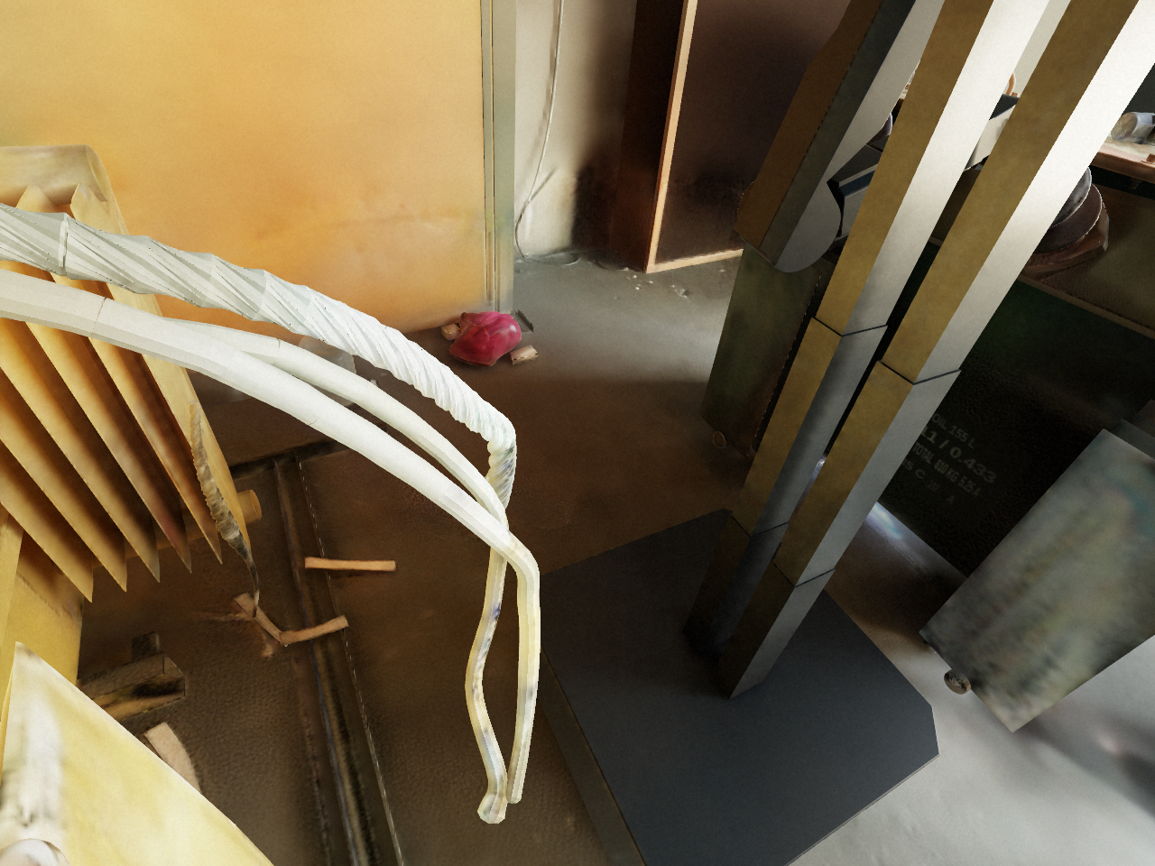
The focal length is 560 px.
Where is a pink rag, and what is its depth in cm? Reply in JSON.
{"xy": [476, 341], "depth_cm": 215.3}
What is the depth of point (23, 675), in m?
0.29
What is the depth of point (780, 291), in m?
1.36
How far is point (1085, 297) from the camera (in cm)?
101.3
